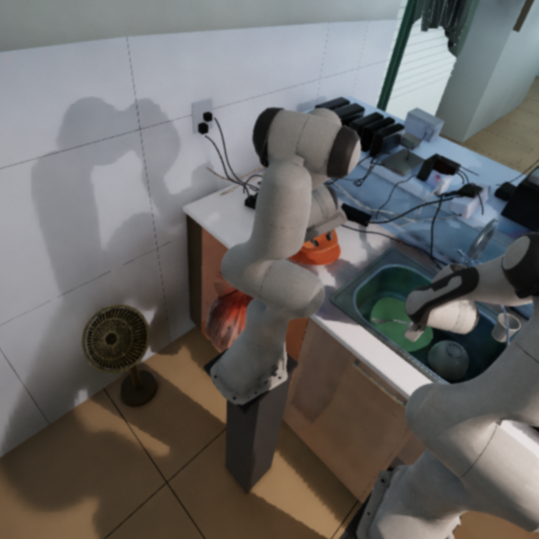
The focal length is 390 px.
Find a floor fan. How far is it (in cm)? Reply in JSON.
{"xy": [117, 335], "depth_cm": 146.0}
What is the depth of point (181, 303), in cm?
197.1
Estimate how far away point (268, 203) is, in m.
0.72
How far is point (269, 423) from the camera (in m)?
1.28
